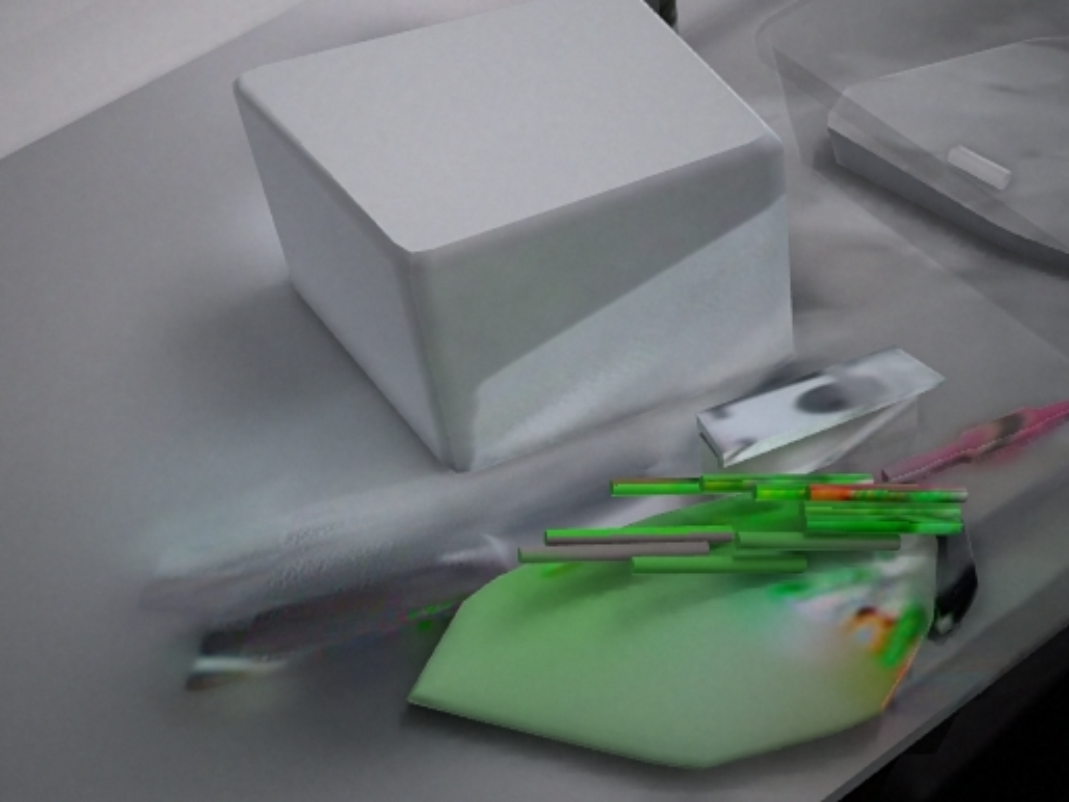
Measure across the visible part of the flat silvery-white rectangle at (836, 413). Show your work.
Physical size ≈ 16.2 cm
Edge pixels: (701, 460), (944, 376)
Size in pixels = √((944 - 701)² + (460 - 376)²) = 257 px
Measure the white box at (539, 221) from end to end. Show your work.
Physical size ≈ 29.4 cm
Edge pixels: (475, 14), (603, 425)
Size in pixels = √((603 - 475)² + (425 - 14)²) = 430 px
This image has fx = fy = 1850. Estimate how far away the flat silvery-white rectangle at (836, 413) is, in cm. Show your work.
Depth = focal length × physical size / size in pixels = 1850 × 16.2 / 257 = 116.6 cm
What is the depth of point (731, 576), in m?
1.113
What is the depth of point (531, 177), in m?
1.151
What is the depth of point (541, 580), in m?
1.149
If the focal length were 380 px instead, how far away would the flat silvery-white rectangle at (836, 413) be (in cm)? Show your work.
Depth = focal length × physical size / size in pixels = 380 × 16.2 / 257 = 24.0 cm
